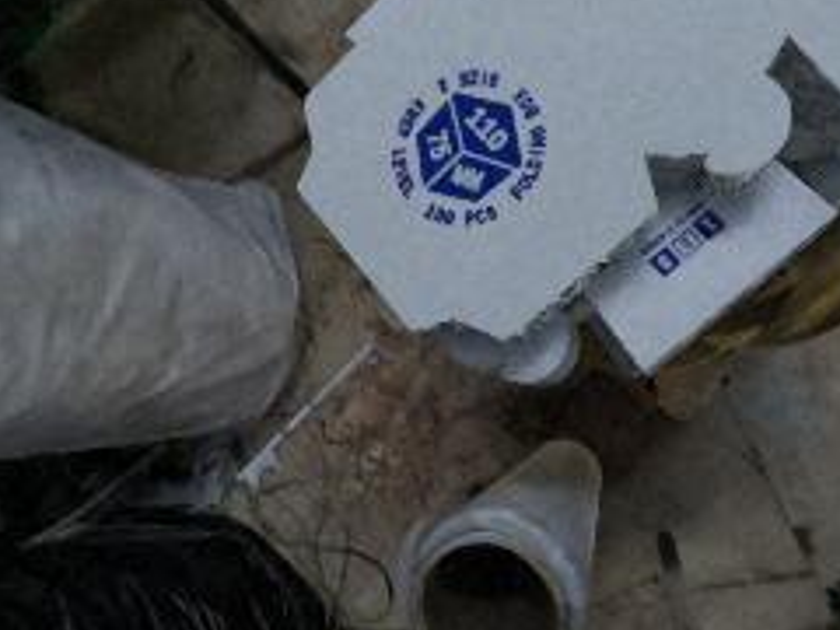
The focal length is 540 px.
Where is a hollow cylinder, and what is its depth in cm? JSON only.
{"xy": [530, 582], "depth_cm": 45.8}
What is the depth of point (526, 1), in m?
0.26
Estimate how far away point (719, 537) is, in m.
0.76
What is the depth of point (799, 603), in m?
0.73
